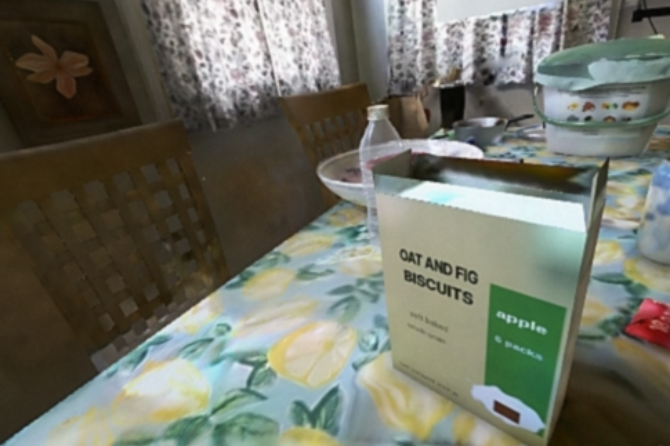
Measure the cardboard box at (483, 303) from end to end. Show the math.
True size ≈ 19.1 cm
Edges: (478, 416), (490, 160)
Size in the image = √((490 − 478)² + (416 − 160)²) = 256 px
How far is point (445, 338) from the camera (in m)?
0.25
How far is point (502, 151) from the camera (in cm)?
92.6
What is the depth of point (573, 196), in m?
0.20
